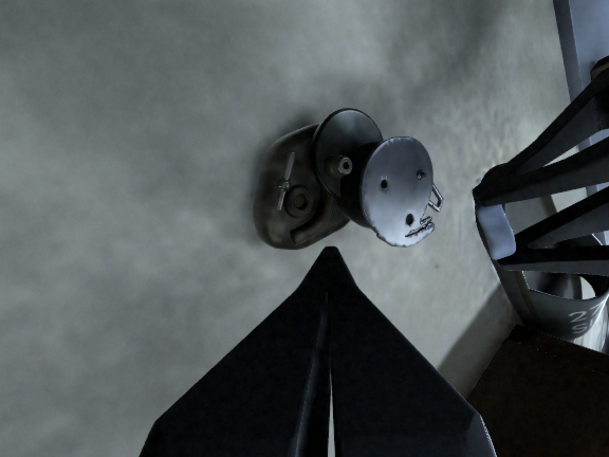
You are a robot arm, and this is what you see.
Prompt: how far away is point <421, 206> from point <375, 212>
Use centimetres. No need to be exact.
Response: Somewhere around 3 centimetres.

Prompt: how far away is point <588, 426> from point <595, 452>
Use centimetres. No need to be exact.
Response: Somewhere around 2 centimetres.

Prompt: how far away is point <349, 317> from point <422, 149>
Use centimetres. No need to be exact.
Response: Somewhere around 12 centimetres.

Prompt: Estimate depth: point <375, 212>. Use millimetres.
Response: About 142 millimetres from the camera.

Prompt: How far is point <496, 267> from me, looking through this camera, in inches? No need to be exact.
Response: The depth is 11 inches.

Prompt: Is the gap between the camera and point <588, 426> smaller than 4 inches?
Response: No.

